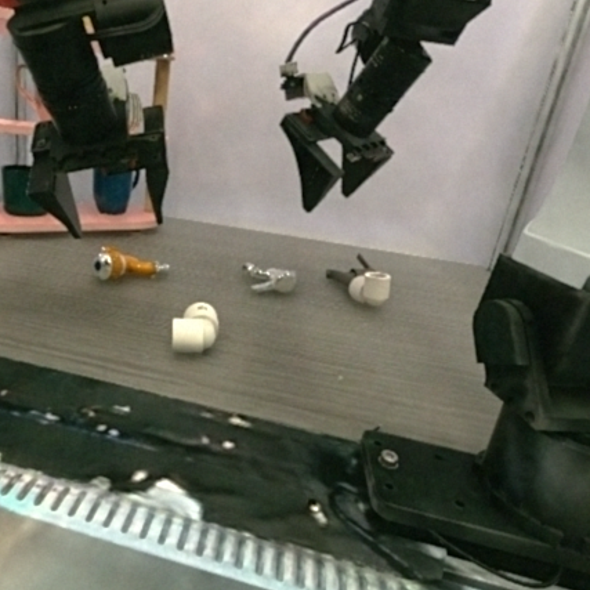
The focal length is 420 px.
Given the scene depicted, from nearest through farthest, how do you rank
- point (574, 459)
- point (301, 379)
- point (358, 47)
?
point (574, 459)
point (301, 379)
point (358, 47)

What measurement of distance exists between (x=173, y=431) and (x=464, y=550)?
7.56 inches

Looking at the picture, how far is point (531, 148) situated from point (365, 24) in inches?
24.74

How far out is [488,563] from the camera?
0.962 ft

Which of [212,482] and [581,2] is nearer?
[212,482]

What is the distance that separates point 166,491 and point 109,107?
312 mm

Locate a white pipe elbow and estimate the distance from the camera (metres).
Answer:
[192, 333], 0.408 metres

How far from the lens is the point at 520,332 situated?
26.7 centimetres

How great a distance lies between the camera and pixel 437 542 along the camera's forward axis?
289mm

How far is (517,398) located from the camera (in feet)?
0.897

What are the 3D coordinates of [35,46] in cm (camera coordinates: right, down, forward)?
(-19.2, -18.4, 25.4)

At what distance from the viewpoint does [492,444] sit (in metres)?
0.307

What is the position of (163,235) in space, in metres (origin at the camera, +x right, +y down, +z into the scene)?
(-0.283, -0.128, 0.821)

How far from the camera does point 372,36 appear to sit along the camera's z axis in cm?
47.4

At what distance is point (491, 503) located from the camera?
0.299 meters

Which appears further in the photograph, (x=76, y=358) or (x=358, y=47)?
(x=358, y=47)

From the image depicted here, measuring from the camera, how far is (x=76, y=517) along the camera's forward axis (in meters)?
0.235

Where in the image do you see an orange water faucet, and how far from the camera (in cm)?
(108, 263), 52.9 cm

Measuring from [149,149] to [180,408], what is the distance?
9.19 inches
